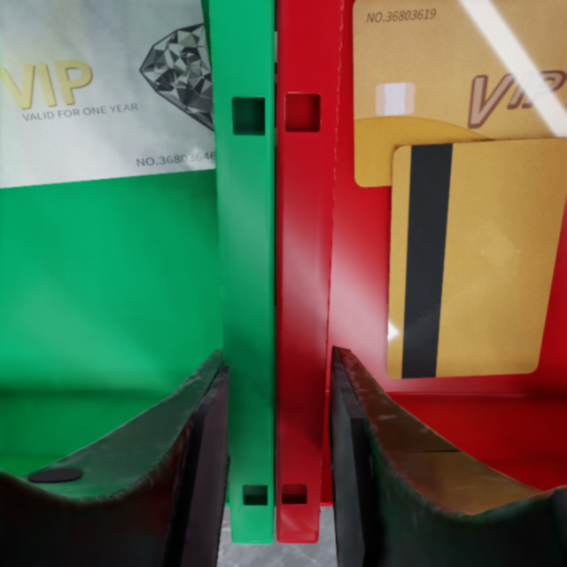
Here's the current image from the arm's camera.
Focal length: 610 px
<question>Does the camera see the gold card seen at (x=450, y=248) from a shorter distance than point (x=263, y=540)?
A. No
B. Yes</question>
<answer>A</answer>
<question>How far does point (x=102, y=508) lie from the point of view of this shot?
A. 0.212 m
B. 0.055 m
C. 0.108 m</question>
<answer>B</answer>
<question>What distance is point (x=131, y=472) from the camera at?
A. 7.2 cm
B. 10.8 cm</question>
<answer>A</answer>
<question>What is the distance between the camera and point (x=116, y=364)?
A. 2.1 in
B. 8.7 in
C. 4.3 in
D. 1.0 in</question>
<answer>B</answer>
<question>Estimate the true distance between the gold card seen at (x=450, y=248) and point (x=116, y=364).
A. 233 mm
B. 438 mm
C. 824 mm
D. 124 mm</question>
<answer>D</answer>
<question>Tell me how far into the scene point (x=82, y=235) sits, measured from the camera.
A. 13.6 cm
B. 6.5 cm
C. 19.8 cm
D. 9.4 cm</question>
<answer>C</answer>
